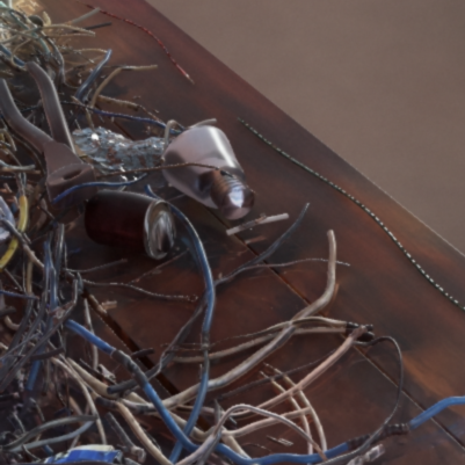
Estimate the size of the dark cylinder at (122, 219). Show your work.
Physical size ≈ 6.3 cm
Edges: (84, 209), (176, 234)
Size in the image = √((176 − 84)² + (234 − 209)²) = 95 px
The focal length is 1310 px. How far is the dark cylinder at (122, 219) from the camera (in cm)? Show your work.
Distance from the camera = focal length × physical size / size in the image = 1310 × 6.3 / 95 = 86.9 cm
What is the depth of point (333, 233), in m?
0.91
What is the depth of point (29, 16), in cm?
109.5
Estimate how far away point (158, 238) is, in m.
0.88
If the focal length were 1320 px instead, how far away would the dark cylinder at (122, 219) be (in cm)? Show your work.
Distance from the camera = focal length × physical size / size in the image = 1320 × 6.3 / 95 = 87.5 cm
